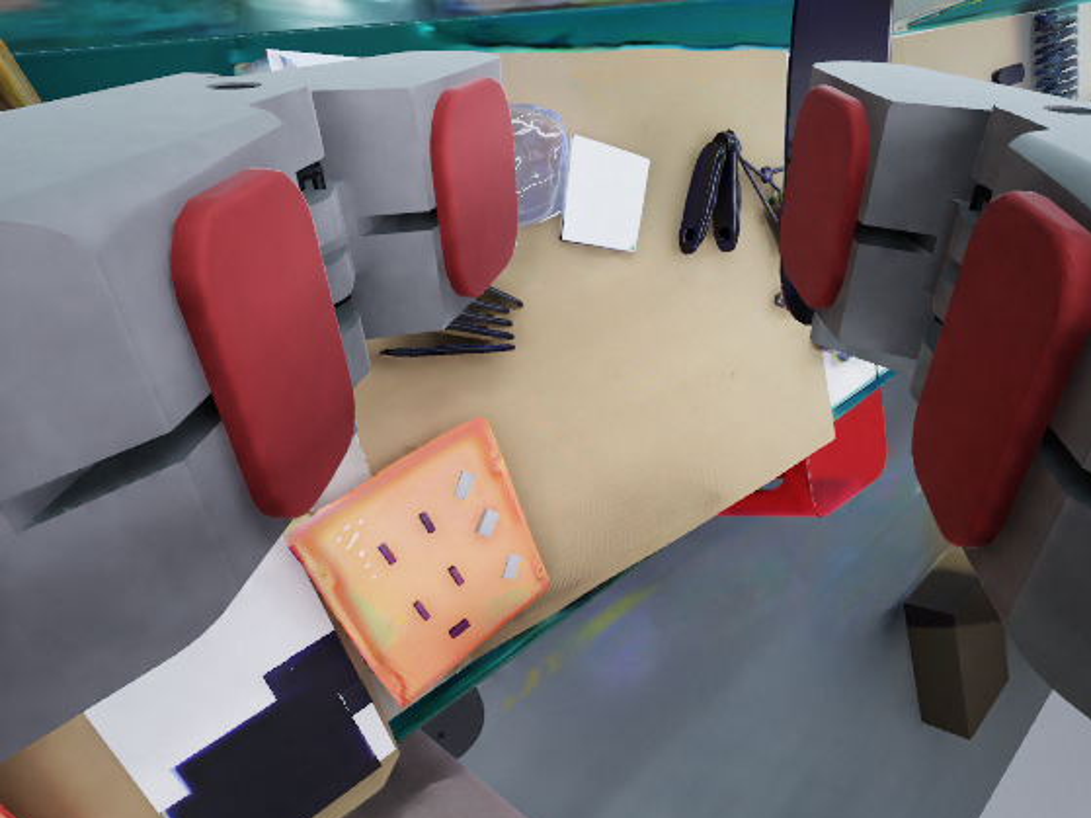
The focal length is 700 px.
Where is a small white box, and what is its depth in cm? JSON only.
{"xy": [617, 209], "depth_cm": 58.1}
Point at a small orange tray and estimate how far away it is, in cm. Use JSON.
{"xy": [403, 526], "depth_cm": 47.0}
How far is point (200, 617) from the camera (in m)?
0.06
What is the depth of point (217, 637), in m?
0.42
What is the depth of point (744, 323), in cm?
71.2
